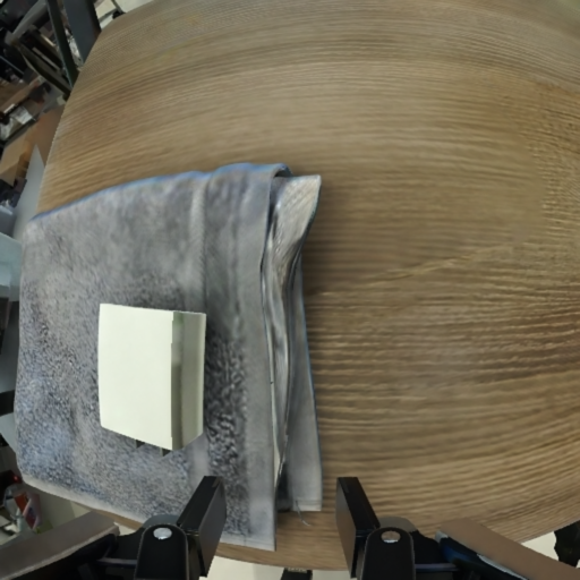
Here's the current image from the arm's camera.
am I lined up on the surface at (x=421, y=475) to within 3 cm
no
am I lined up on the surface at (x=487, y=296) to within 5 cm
no
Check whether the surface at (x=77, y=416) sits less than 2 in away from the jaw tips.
no
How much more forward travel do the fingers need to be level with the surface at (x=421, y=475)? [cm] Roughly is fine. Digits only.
1
